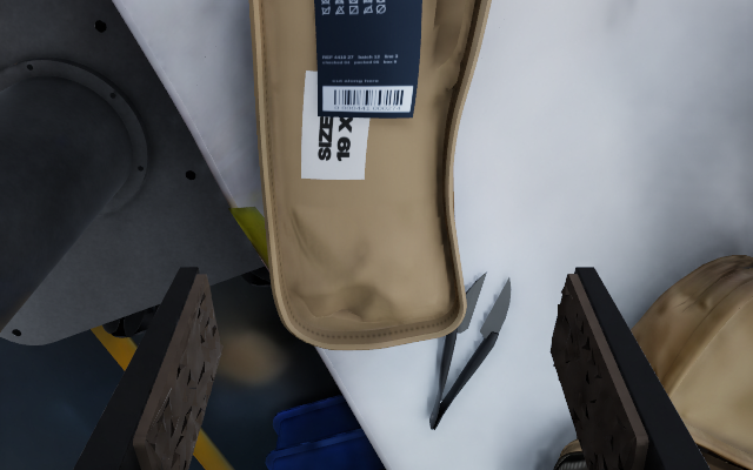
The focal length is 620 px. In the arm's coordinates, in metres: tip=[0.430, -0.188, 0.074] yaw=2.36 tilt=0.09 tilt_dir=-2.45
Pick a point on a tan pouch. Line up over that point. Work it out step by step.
Tan pouch: at (335, 213)
Where the gripper would land: (380, 157)
Gap right in the picture ≈ -0.018 m
Gap up in the picture ≈ -0.023 m
Picture right, in the arm's axes = (cos(yaw), sin(yaw)) = (cos(2.36), sin(2.36)) = (-0.710, 0.704)
Picture up, in the arm's axes = (-sin(yaw), cos(yaw)) = (-0.704, -0.710)
Move = gap right * picture right + gap up * picture up = -0.018 * (-0.710, 0.704) + (-0.023) * (-0.704, -0.710) = (0.029, 0.004) m
Target = tip + move = (0.430, -0.188) + (0.029, 0.004) = (0.459, -0.184) m
Length of the move = sqrt(0.029^2 + 0.004^2) = 0.029 m
Lined up already (within 0.02 m)? 0.029 >= 0.02, so no
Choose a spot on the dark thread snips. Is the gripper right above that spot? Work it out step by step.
Dark thread snips: at (493, 319)
Where the gripper would land: (380, 157)
Gap right in the picture ≈ 0.060 m
Gap up in the picture ≈ -0.108 m
Picture right, in the arm's axes = (cos(yaw), sin(yaw)) = (cos(2.36), sin(2.36)) = (-0.710, 0.704)
Picture up, in the arm's axes = (-sin(yaw), cos(yaw)) = (-0.704, -0.710)
Move = gap right * picture right + gap up * picture up = 0.060 * (-0.710, 0.704) + (-0.108) * (-0.704, -0.710) = (0.033, 0.119) m
Target = tip + move = (0.430, -0.188) + (0.033, 0.119) = (0.463, -0.069) m
Length of the move = sqrt(0.033^2 + 0.119^2) = 0.123 m
Lined up (within 0.02 m)? 0.123 >= 0.02, so no
